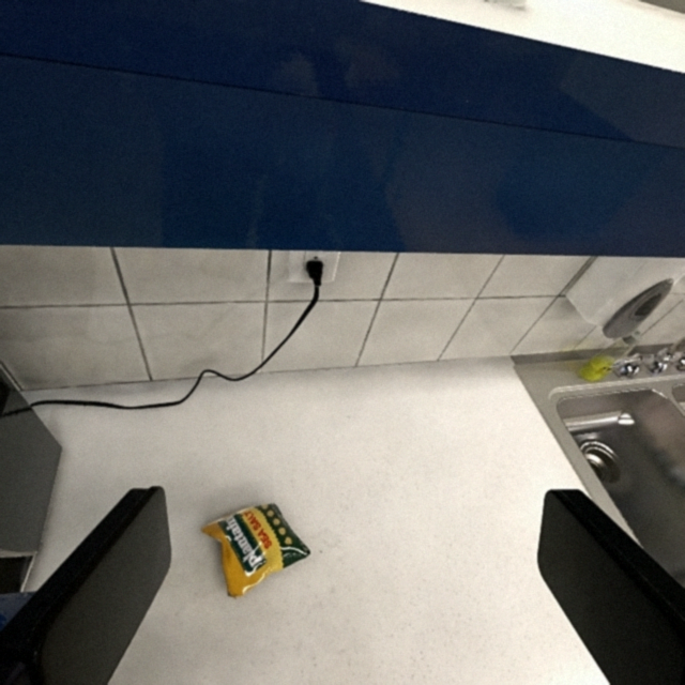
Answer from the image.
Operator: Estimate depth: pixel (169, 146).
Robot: Approximately 107 millimeters.
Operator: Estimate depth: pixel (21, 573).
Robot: Approximately 506 millimeters.
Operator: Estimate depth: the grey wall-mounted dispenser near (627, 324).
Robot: Approximately 742 millimeters.
